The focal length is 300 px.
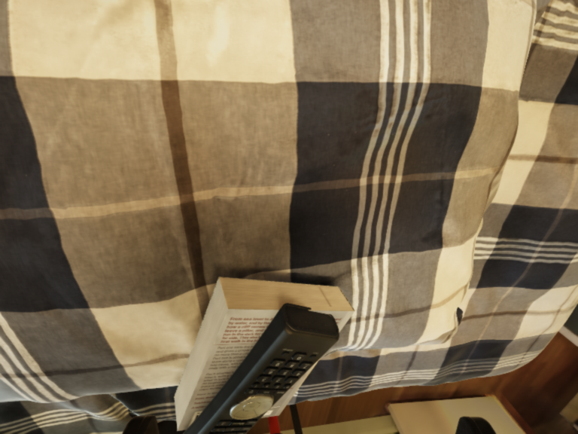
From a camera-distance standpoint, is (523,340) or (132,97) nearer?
(132,97)

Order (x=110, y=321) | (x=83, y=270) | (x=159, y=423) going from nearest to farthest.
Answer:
(x=83, y=270) < (x=110, y=321) < (x=159, y=423)

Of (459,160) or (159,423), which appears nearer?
(459,160)

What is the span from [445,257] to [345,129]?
0.188 metres

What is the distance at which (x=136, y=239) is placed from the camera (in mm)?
196

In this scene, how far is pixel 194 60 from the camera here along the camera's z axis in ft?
0.573

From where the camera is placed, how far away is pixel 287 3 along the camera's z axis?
0.187 meters

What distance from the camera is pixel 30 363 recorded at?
9.30 inches

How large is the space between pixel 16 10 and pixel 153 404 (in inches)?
22.22

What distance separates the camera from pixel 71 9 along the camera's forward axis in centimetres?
15.9

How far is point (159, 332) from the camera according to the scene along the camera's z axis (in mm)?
241

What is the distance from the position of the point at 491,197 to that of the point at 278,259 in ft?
0.924

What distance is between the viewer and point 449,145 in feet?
0.844

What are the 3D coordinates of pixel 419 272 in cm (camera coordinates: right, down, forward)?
(13.2, 5.6, 30.2)

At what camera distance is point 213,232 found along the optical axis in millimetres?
219

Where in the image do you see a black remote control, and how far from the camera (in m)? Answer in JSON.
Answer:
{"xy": [272, 374], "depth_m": 0.216}

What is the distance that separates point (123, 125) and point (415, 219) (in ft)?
0.824

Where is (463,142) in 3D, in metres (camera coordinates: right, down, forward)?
(0.151, -0.065, 0.258)
